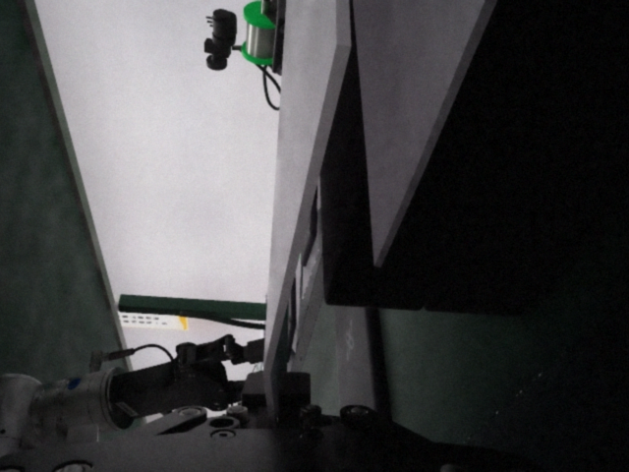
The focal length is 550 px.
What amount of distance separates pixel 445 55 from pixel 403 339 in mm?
275

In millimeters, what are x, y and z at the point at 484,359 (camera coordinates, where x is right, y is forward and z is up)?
(69, 226, -50)

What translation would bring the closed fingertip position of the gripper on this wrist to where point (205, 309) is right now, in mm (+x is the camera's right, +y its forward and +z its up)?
(-270, 1268, -142)

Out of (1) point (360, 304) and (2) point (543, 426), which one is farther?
(1) point (360, 304)

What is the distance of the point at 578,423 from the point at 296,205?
112mm

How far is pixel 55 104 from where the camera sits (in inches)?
34.48

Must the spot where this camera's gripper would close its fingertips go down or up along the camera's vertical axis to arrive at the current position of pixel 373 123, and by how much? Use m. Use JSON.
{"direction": "up", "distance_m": 0.072}

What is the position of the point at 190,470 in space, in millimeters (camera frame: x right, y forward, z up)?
(-20, 87, -37)

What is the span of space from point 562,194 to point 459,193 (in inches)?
1.06

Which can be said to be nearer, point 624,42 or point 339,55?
point 339,55

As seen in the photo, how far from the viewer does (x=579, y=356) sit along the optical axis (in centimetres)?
14.7

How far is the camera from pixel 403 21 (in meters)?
0.11

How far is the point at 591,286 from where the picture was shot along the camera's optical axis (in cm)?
16.1

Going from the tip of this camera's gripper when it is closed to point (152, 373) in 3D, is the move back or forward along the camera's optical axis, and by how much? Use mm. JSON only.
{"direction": "forward", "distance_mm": 343}

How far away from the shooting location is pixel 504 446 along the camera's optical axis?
0.604 ft

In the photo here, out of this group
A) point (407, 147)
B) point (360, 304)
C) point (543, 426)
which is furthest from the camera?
point (360, 304)

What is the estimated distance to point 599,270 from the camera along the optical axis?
158 millimetres

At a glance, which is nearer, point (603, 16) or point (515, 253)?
point (603, 16)

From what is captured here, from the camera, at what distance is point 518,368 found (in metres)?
0.20

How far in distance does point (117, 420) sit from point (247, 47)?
0.67 metres

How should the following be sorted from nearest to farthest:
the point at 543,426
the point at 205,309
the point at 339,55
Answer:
1. the point at 339,55
2. the point at 543,426
3. the point at 205,309

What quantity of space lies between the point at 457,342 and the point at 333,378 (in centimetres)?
32.7

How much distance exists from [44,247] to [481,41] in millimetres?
927

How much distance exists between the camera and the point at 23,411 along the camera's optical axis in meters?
0.52

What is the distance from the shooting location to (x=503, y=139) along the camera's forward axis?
13.5cm

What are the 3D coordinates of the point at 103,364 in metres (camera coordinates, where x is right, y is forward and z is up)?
(-0.526, 1.376, -0.320)

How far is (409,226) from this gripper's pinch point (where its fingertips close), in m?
0.06
